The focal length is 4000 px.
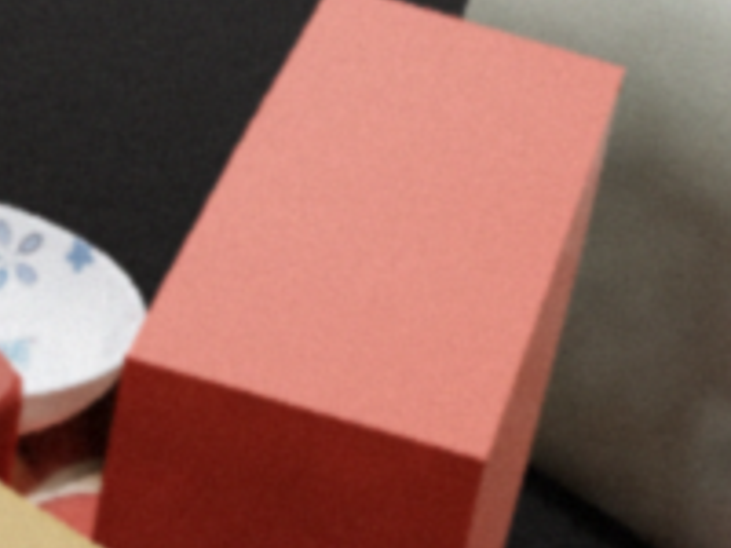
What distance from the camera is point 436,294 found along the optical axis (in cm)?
109.7

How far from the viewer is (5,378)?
1101 millimetres

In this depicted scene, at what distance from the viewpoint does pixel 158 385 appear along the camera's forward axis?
1.029 m

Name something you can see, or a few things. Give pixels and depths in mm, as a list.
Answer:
- red box (349, 542): 1033 mm

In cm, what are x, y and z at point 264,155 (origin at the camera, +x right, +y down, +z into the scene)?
(-2.9, -3.4, 115.9)

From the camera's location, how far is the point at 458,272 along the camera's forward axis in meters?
1.112

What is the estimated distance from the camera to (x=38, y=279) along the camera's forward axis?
163.8 centimetres

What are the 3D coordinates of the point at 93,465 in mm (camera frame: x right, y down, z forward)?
(-105, 74, 1546)

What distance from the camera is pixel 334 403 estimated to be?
1027 mm

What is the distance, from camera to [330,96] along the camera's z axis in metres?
1.207

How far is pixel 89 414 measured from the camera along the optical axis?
1.583 meters
